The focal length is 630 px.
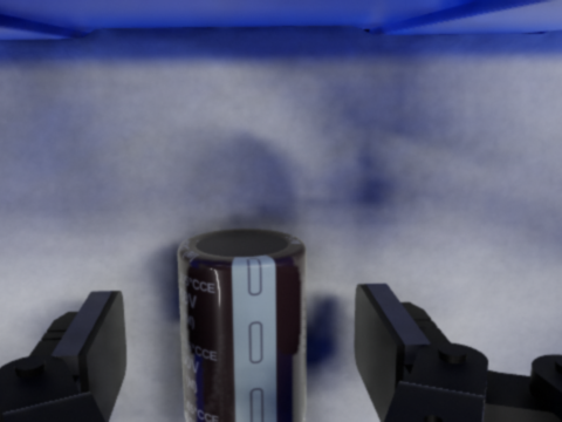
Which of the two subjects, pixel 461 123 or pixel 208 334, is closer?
pixel 208 334

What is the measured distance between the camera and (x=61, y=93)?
152 millimetres

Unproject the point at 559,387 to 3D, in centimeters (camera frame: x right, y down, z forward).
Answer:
(4.4, 2.8, 10.3)

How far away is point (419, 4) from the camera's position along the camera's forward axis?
97 millimetres

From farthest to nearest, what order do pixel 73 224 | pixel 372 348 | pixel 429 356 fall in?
pixel 73 224 → pixel 372 348 → pixel 429 356

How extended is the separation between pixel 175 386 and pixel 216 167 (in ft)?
0.204

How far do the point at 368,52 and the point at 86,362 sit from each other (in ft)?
0.314

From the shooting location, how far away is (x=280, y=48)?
5.98 inches

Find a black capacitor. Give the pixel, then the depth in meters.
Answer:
[252,295], 0.137 meters

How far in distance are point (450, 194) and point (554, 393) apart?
0.235ft

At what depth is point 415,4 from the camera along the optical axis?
0.096 meters

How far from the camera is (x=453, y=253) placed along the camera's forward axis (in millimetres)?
170

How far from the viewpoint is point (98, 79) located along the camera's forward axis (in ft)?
0.498

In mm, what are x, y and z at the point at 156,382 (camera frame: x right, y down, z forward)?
(-34, 47, 172)

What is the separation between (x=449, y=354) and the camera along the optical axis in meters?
0.110

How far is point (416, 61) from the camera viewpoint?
0.511 feet

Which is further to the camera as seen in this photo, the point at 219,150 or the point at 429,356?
the point at 219,150

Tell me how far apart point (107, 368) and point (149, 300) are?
0.036 metres
